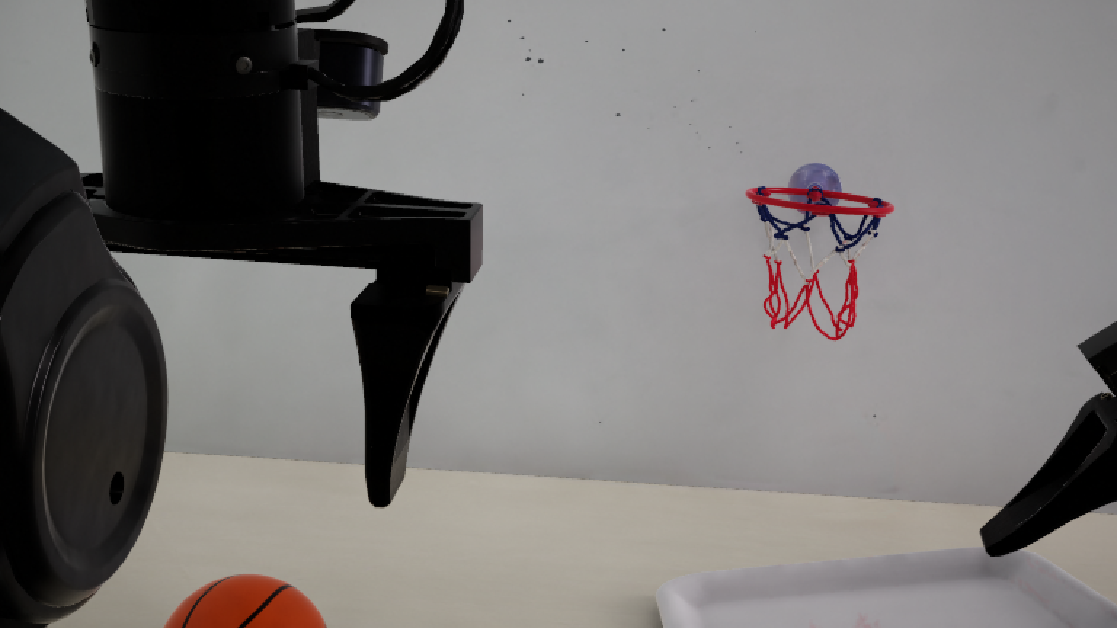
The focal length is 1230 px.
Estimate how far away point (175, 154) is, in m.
0.333
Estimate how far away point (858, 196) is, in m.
0.889
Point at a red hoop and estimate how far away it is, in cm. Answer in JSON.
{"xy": [805, 198], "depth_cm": 92.6}
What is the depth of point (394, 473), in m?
0.383
